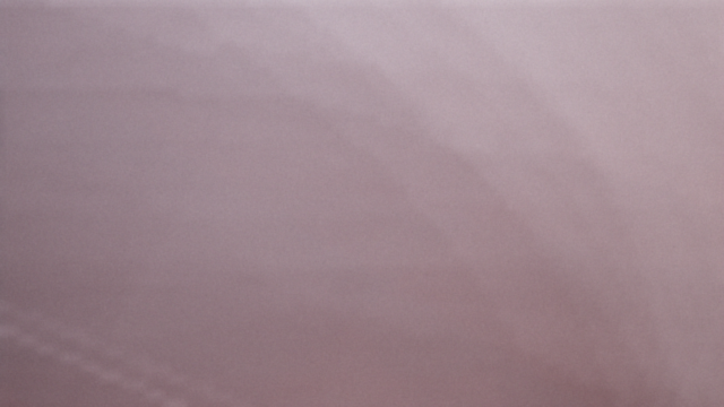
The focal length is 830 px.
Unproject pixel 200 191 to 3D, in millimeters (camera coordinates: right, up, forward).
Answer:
(-11, 1, 55)

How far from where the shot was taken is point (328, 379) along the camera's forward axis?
58mm

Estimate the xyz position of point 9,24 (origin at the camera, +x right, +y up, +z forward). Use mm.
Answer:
(-22, 11, 53)

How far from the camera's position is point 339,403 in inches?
2.30

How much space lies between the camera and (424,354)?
57 millimetres

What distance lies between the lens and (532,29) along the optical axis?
5.2 cm

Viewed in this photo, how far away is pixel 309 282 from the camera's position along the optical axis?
0.056 meters

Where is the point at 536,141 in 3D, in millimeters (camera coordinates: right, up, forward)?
(11, 4, 54)

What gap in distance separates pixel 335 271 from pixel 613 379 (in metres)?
0.021

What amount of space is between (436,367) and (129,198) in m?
0.024

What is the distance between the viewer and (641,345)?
5.7 cm

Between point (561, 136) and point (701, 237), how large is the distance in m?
0.012

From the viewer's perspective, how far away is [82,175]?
2.17 inches

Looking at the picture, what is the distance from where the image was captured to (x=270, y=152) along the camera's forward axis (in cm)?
5.4

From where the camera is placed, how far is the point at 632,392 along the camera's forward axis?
58mm

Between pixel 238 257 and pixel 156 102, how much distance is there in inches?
0.45

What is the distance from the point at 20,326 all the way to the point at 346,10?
0.102ft
